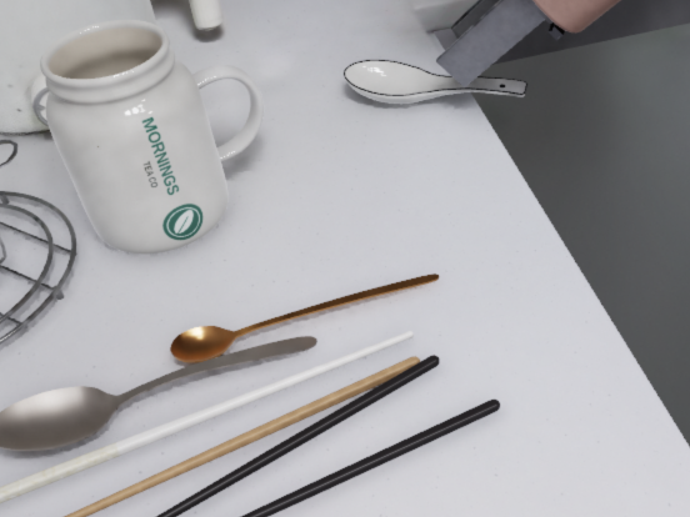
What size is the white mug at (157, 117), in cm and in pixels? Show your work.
Actual size ≈ 12.8 cm
Endpoints: (114, 20), (208, 232)
Apparent size = √((208 - 114)² + (232 - 20)²) = 232 px
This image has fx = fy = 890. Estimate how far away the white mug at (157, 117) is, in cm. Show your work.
Distance from the camera = focal length · actual size / apparent size = 890 · 12.8 / 232 = 49.1 cm
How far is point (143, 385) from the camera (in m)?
0.433
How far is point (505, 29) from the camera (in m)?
0.550
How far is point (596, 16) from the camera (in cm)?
49.0
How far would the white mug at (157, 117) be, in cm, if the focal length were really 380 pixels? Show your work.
Distance from the camera = focal length · actual size / apparent size = 380 · 12.8 / 232 = 21.0 cm
